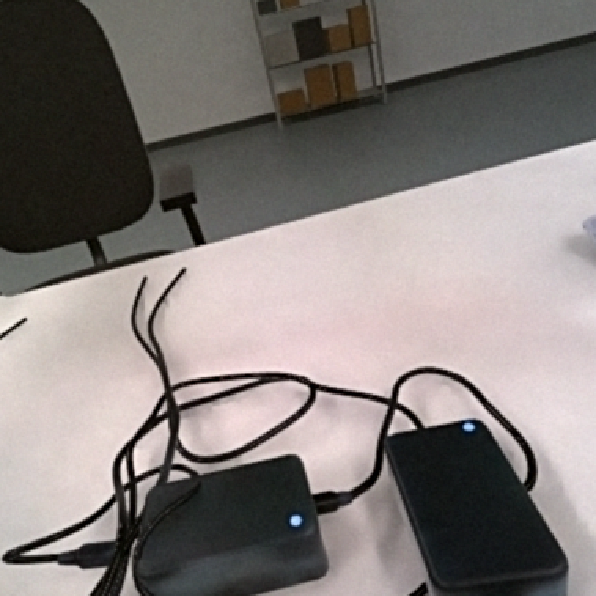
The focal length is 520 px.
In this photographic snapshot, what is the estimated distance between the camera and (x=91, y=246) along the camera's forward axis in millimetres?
1422

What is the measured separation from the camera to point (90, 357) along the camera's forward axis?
0.471m

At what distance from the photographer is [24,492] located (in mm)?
336

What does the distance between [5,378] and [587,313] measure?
48.9cm

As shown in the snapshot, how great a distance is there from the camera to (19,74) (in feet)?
3.934

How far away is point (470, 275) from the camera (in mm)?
453

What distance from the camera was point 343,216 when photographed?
63.9cm

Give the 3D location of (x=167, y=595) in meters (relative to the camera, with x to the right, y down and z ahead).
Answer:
(-0.059, 0.135, 0.233)

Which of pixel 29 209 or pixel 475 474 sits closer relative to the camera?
pixel 475 474

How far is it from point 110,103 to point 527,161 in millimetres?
992

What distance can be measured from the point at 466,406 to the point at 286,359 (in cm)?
14.1

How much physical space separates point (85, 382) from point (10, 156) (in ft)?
3.428

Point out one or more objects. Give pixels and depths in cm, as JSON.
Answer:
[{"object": "power brick", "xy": [480, 489], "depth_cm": 22.7}]

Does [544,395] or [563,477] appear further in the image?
[544,395]

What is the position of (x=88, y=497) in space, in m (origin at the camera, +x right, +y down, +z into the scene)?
(-0.131, 0.125, 0.320)

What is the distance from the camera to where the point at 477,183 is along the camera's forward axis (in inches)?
25.12

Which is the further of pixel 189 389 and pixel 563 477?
pixel 189 389

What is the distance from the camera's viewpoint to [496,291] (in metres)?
0.424
